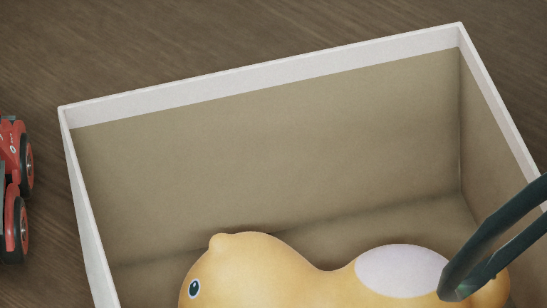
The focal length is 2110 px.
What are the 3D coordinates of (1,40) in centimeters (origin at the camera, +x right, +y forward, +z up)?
(-14.2, 110.0, 5.9)

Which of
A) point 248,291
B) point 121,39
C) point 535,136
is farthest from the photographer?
point 121,39

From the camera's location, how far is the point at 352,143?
96.0 centimetres

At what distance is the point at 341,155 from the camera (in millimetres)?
964

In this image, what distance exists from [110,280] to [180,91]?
118 millimetres

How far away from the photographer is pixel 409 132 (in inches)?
37.98

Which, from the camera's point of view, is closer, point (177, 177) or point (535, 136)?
point (177, 177)

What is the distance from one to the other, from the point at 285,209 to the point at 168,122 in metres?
0.084

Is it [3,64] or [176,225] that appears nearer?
[176,225]

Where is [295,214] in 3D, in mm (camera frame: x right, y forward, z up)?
(10, 980, -28)

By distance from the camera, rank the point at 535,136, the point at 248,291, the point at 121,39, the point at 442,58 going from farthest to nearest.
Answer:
1. the point at 121,39
2. the point at 535,136
3. the point at 442,58
4. the point at 248,291

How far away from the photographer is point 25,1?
44.22 inches

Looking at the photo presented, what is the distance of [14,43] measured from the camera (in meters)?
1.098

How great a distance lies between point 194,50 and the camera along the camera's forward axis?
42.75 inches

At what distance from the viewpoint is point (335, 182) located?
973mm

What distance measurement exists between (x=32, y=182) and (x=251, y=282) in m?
0.178

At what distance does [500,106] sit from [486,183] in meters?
0.063

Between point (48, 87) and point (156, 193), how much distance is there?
0.477 feet

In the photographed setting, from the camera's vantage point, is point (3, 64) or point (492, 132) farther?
point (3, 64)

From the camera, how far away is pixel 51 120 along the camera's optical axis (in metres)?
1.053

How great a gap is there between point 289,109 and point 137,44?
0.177 meters

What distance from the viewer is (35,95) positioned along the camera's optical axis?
106.7 centimetres

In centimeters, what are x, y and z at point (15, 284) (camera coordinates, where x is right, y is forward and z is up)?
(-11.9, 97.2, -6.0)
